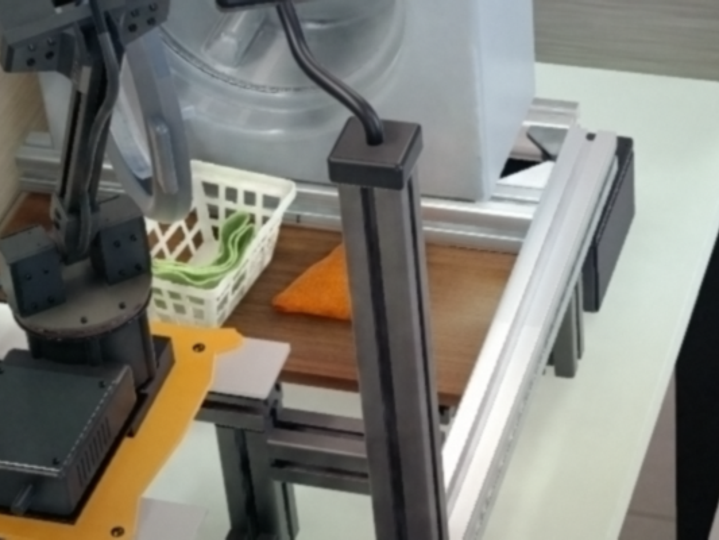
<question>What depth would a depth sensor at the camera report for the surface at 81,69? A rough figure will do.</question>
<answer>The depth is 150cm.</answer>
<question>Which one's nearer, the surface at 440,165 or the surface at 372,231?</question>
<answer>It looks like the surface at 372,231 is nearer.</answer>
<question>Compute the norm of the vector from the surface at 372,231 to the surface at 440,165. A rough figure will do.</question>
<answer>About 49cm.</answer>
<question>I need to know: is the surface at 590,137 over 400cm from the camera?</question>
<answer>No</answer>
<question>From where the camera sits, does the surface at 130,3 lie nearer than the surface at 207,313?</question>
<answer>Yes</answer>
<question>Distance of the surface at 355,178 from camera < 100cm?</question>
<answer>No</answer>
